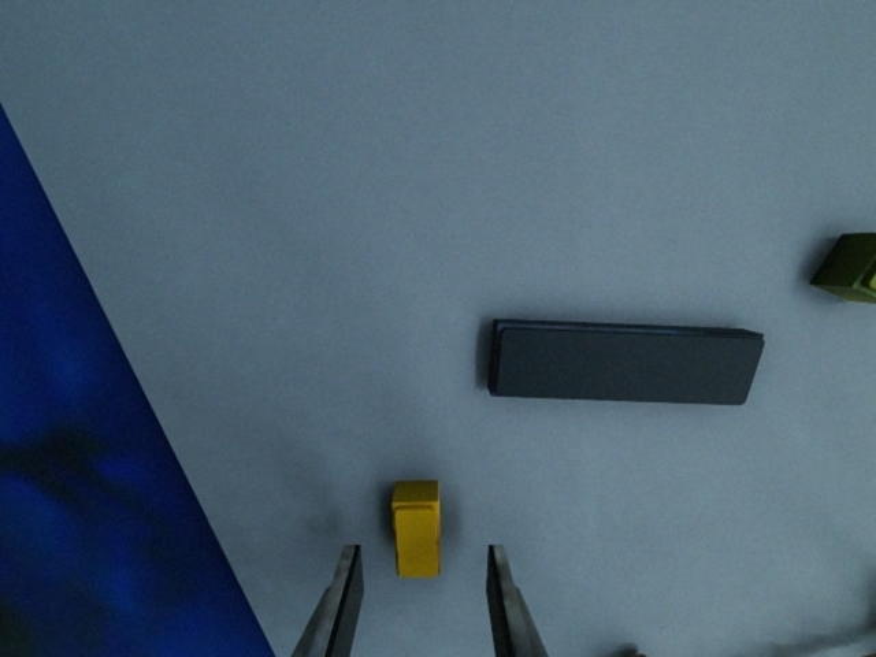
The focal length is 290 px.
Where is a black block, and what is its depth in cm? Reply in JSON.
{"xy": [533, 364], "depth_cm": 8.6}
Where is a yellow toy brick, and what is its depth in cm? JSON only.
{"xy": [408, 498], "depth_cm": 9.8}
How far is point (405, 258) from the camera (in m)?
0.09
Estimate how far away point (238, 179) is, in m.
0.08
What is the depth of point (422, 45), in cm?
7.4
